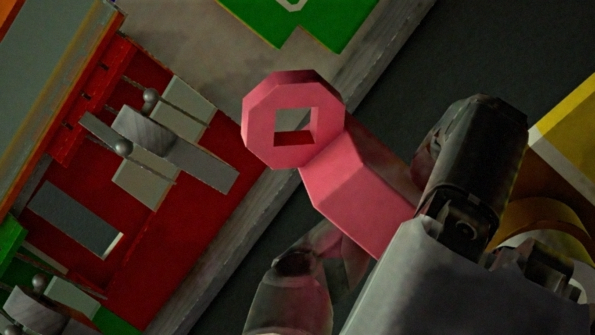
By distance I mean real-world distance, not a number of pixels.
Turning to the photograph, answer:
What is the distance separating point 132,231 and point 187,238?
0.096 feet

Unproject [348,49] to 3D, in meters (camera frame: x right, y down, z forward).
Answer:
(0.025, -0.057, 0.848)

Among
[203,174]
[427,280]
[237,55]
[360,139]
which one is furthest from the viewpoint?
[237,55]

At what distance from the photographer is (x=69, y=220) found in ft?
3.165

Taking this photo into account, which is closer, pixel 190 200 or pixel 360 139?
pixel 360 139

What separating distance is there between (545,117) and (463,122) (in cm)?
21.1

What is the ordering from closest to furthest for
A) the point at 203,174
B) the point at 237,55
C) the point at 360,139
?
1. the point at 360,139
2. the point at 203,174
3. the point at 237,55

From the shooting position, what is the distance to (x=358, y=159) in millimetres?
446

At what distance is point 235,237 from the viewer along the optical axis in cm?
83.3

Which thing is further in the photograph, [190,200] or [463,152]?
[190,200]

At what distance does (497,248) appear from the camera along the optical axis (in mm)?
410

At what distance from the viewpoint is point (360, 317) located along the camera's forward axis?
38.0cm

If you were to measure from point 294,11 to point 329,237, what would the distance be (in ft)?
1.082

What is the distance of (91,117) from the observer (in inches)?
30.45

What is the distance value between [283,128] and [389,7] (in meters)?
0.078

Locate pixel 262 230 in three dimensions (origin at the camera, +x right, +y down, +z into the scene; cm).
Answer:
(-1.6, 3.0, 83.2)

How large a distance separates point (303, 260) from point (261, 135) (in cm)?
3.8

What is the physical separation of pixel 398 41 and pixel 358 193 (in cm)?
39.3

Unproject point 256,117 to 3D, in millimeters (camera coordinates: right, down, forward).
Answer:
(-11, -13, 450)

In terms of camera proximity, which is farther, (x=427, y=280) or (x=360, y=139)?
(x=360, y=139)

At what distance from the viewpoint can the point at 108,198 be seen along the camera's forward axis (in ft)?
2.745

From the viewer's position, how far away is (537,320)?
0.377 meters

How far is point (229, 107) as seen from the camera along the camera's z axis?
0.827 m
